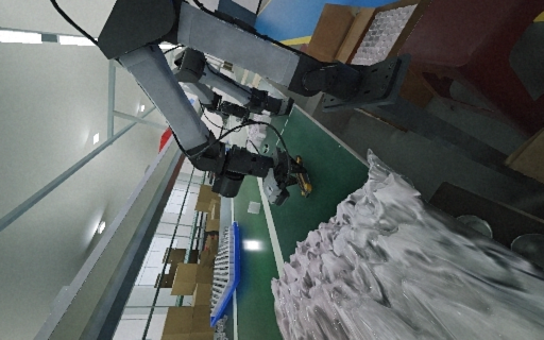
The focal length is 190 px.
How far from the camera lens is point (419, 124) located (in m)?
0.468

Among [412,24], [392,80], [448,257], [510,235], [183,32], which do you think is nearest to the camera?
[448,257]

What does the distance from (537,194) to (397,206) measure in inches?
32.76

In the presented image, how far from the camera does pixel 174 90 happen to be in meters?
0.344

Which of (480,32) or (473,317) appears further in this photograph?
(480,32)

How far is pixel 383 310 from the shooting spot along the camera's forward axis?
0.602ft

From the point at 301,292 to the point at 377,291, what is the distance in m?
0.120

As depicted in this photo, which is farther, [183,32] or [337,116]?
[337,116]

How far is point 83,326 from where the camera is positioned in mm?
323

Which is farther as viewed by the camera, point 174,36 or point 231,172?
point 231,172

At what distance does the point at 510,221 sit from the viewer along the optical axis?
1.546 ft

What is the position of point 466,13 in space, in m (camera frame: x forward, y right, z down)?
(0.535, 0.541, -0.435)

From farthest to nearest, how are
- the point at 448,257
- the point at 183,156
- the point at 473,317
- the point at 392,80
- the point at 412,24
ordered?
1. the point at 183,156
2. the point at 412,24
3. the point at 392,80
4. the point at 448,257
5. the point at 473,317

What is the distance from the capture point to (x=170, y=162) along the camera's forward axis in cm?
80.1

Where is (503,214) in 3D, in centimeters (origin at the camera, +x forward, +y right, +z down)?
(48.5, 58.2, 11.1)

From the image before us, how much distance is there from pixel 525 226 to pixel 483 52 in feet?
1.435

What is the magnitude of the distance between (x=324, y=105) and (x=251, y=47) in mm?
244

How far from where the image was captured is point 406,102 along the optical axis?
442 mm

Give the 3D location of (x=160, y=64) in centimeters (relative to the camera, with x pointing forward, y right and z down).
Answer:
(32.0, -18.5, -17.6)

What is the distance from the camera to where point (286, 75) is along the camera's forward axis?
350mm

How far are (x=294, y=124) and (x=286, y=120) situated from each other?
0.099 m

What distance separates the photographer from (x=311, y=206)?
0.481 m

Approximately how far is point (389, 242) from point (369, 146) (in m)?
1.271
